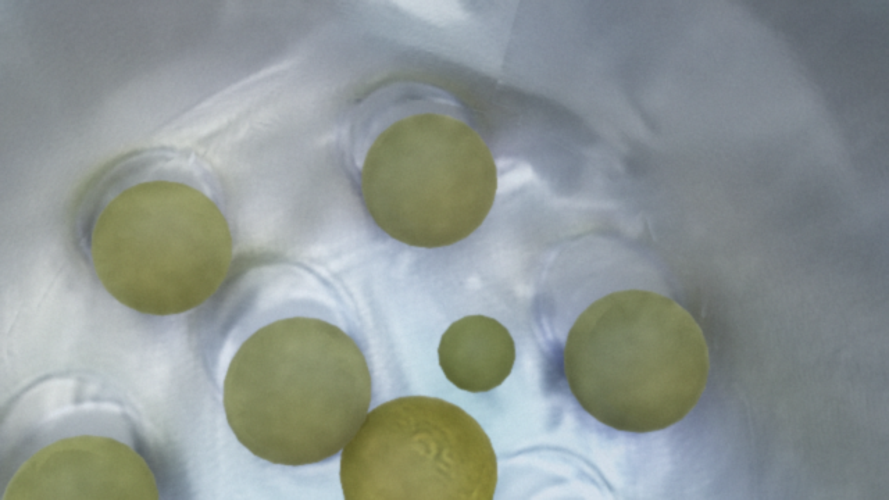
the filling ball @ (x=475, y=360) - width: 19 millimeters.
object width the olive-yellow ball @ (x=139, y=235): 33 millimeters.
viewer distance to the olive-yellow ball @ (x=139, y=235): 202 millimeters.
